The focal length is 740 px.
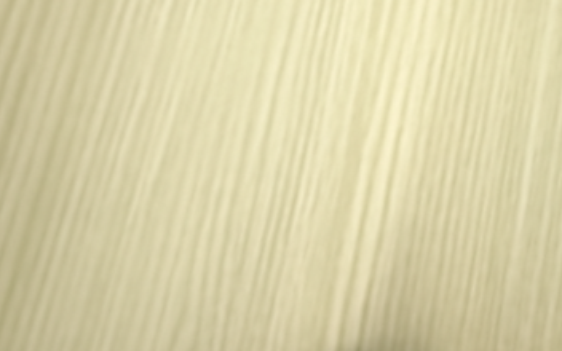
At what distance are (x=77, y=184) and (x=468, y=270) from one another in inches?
4.99

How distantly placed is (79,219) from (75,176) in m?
0.01

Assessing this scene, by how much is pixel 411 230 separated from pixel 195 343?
0.07 meters

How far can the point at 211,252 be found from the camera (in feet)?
0.78

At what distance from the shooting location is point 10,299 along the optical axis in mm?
243

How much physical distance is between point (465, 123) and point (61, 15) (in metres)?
0.14

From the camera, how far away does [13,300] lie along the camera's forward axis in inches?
9.57

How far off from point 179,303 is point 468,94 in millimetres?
113

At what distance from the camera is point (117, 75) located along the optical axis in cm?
25.4

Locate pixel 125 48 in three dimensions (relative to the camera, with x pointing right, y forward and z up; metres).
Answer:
(-0.050, 0.255, 0.042)

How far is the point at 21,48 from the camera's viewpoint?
0.853 feet

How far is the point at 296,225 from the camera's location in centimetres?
23.5

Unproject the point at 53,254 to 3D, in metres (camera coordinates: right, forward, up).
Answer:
(-0.069, 0.244, -0.024)

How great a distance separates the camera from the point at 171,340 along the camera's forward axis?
234 millimetres

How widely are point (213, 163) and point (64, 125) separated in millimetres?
50

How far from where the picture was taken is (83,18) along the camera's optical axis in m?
0.26

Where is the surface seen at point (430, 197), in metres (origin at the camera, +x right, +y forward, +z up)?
(0.047, 0.231, -0.007)

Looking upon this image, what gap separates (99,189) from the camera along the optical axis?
247 millimetres
